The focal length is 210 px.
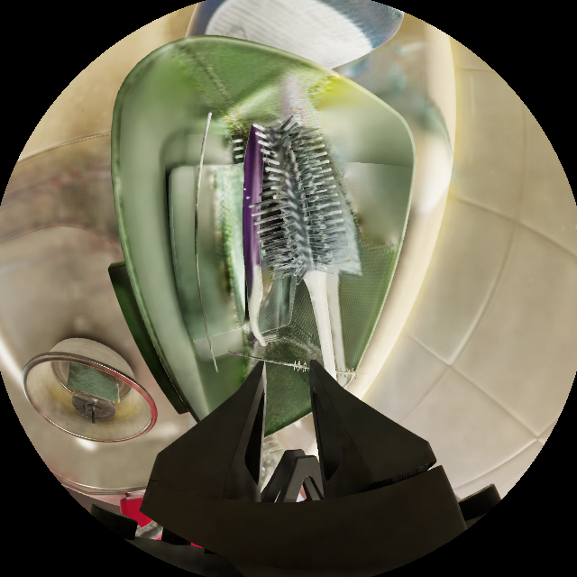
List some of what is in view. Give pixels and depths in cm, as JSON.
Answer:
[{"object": "purple toothbrush", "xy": [253, 242], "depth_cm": 10.9}, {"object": "round dish", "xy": [134, 422], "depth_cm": 25.8}, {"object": "dark grey round disc", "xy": [91, 404], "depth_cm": 19.9}]

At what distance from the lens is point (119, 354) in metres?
0.256

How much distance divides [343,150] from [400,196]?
44 millimetres

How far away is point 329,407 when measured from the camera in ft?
0.207

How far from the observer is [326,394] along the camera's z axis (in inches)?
2.65

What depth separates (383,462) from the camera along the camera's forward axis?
0.103ft

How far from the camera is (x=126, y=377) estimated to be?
0.649 ft

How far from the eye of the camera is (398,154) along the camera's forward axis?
0.242 feet

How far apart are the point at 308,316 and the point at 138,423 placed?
388mm

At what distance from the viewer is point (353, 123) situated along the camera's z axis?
7.2 cm

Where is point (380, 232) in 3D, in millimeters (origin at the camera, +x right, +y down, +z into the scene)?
(48, -29, 98)

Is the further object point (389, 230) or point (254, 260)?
point (254, 260)

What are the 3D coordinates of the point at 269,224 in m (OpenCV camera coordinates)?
(-0.012, -0.038, 0.121)

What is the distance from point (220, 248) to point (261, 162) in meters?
0.049

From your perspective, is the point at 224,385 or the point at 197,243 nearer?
the point at 197,243

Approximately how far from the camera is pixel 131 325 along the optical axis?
4.5 centimetres

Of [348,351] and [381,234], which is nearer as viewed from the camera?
[381,234]

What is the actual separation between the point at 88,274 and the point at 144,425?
27.6 cm
